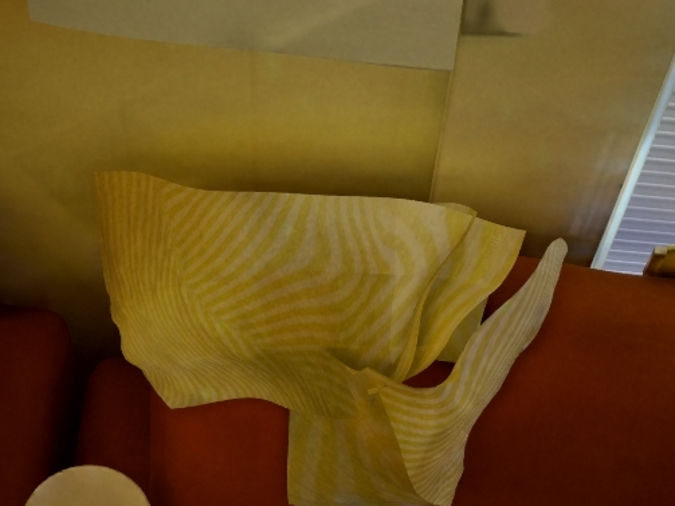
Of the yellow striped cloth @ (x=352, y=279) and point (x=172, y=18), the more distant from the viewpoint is the yellow striped cloth @ (x=352, y=279).
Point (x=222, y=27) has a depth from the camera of 1.16 metres.
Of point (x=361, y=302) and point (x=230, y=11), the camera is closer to point (x=230, y=11).
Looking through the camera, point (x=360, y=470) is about 1.41 metres away.
